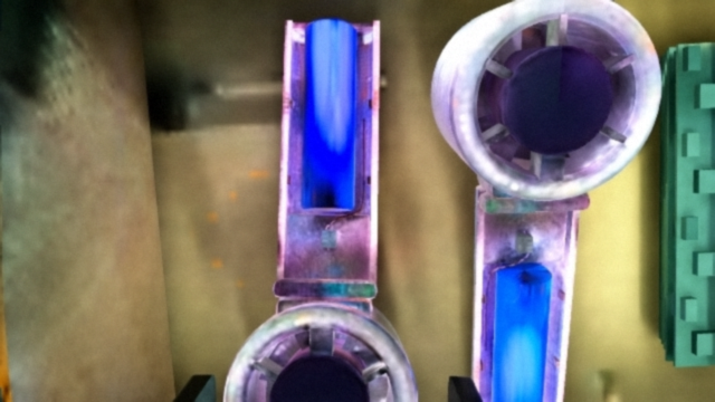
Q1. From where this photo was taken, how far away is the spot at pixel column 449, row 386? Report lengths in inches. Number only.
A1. 5.8

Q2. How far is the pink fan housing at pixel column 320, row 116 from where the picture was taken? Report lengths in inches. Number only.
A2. 6.7

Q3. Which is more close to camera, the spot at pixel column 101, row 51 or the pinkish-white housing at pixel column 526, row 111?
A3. pinkish-white housing at pixel column 526, row 111

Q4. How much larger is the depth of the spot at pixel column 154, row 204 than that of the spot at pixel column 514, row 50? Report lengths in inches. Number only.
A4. 1.4

